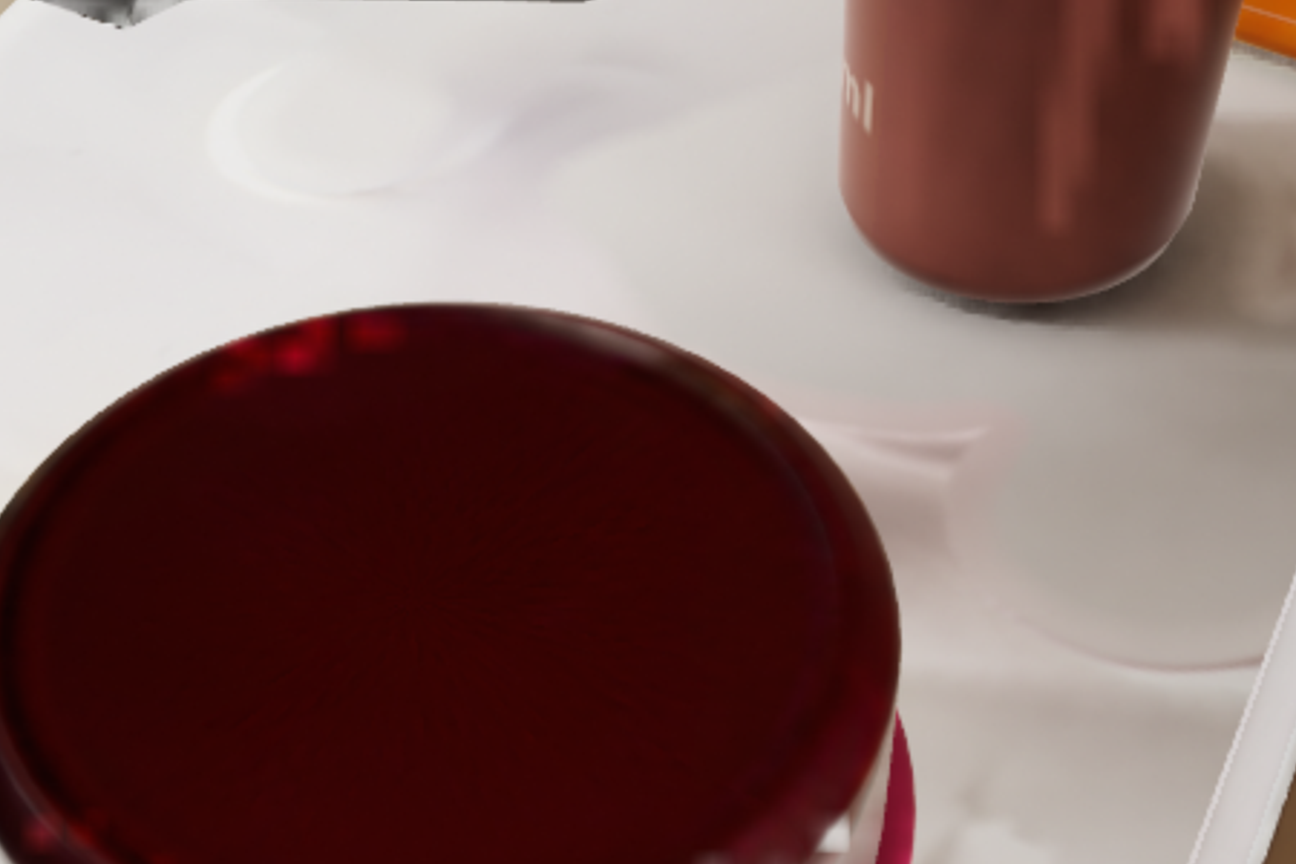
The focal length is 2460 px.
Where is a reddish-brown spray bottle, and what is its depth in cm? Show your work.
Pixel: (997, 18)
Edges: (844, 1), (1237, 16)
Span in pixels = √((1237 − 844)² + (16 − 1)²) = 393 px
Physical span ≈ 6.3 cm
Depth = focal length × physical span / span in pixels = 2460 × 6.3 / 393 = 39.4 cm
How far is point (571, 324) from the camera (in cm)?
16.3
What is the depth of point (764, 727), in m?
0.14
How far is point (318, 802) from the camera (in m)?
0.14
